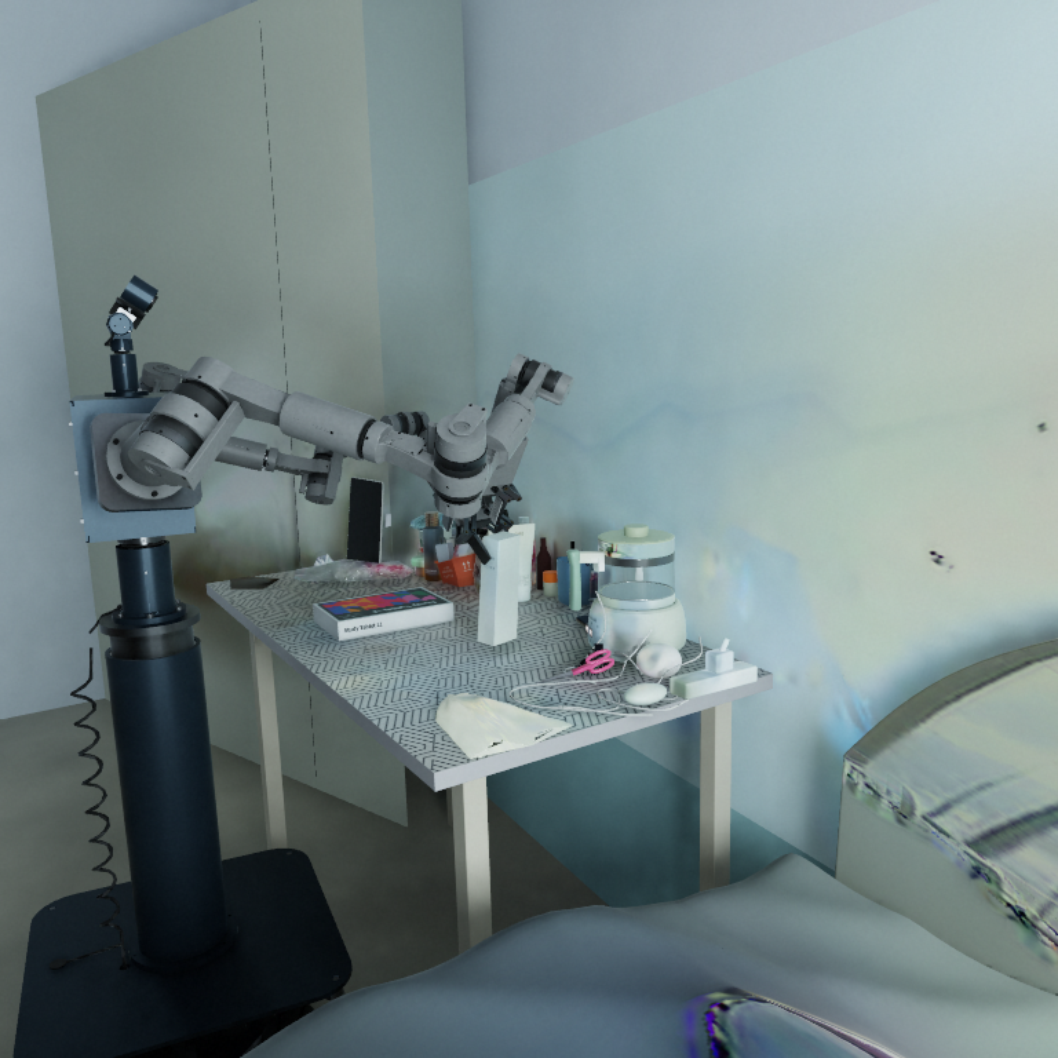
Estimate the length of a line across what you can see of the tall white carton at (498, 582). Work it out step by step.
Physical span ≈ 21.5 cm
Edge pixels: (497, 644), (500, 532)
Apparent span = √((500 − 497)² + (644 − 532)²) = 112 px
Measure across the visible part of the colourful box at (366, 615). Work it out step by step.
Physical span ≈ 29.1 cm
Edge pixels: (317, 623), (452, 602)
Apparent span = √((452 − 317)² + (623 − 602)²) = 137 px
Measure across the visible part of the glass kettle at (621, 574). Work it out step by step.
Physical span ≈ 19.3 cm
Edge pixels: (570, 575), (674, 573)
Apparent span = √((674 − 570)² + (575 − 573)²) = 104 px
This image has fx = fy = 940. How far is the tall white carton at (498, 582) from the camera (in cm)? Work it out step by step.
Distance from the camera = focal length × physical span ÷ apparent span = 940 × 21.5 ÷ 112 = 180.4 cm
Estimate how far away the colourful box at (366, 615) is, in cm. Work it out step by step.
Distance from the camera = focal length × physical span ÷ apparent span = 940 × 29.1 ÷ 137 = 199.7 cm
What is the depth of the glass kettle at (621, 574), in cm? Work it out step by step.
Distance from the camera = focal length × physical span ÷ apparent span = 940 × 19.3 ÷ 104 = 174.4 cm
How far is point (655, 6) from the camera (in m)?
1.730
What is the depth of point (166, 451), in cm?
116.8
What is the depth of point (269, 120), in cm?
254.3
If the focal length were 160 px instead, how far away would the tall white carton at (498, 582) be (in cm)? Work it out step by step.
Distance from the camera = focal length × physical span ÷ apparent span = 160 × 21.5 ÷ 112 = 30.7 cm
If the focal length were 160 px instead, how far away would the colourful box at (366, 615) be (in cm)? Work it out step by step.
Distance from the camera = focal length × physical span ÷ apparent span = 160 × 29.1 ÷ 137 = 34.0 cm
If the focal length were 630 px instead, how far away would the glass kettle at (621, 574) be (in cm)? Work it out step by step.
Distance from the camera = focal length × physical span ÷ apparent span = 630 × 19.3 ÷ 104 = 116.9 cm
